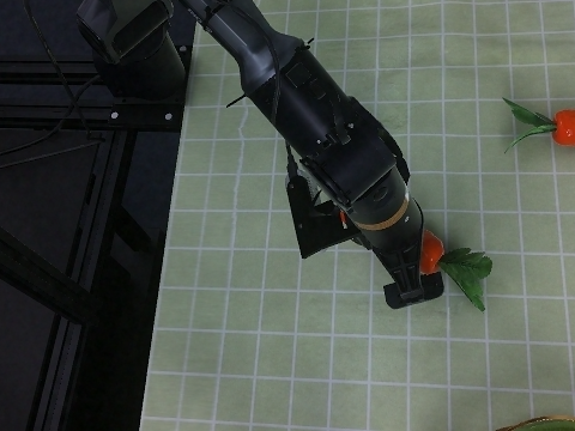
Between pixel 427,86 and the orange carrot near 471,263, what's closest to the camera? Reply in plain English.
The orange carrot near 471,263 sits closer.
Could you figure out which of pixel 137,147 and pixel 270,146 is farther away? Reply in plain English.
Pixel 137,147 is further away.
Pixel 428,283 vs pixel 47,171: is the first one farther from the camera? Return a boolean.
false
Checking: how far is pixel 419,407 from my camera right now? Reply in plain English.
I'd estimate 69.6cm.
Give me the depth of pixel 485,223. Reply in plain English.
Close to 76.4cm.
